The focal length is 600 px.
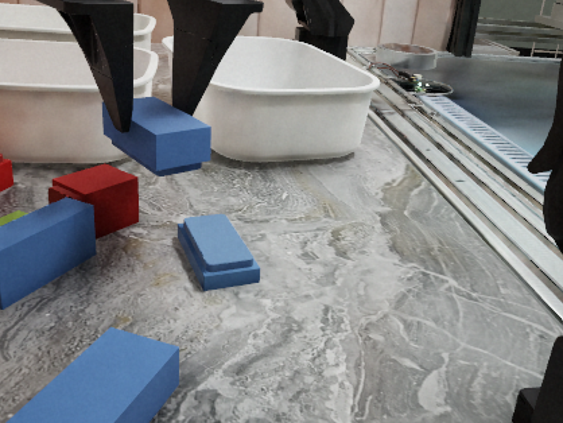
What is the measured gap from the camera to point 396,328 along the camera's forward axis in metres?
0.30

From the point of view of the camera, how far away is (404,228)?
41.0cm

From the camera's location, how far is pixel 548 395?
0.21 meters

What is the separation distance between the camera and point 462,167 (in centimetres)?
55.3

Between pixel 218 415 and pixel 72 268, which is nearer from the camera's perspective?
pixel 218 415

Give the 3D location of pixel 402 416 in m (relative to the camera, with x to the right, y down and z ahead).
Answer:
(0.050, 0.085, 0.250)

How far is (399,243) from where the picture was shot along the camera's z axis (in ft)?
1.28

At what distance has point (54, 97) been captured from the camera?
1.419 ft

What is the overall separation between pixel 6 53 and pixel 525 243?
1.564 ft

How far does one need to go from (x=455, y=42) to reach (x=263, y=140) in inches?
28.54

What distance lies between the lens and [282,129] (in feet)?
1.58

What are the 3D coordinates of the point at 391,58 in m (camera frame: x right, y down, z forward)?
(0.174, -0.241, 0.926)

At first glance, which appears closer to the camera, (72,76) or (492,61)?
(72,76)

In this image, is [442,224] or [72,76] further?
[72,76]

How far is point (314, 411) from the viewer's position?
250mm

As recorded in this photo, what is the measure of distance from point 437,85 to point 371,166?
374 mm

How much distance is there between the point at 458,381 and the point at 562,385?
2.77 inches
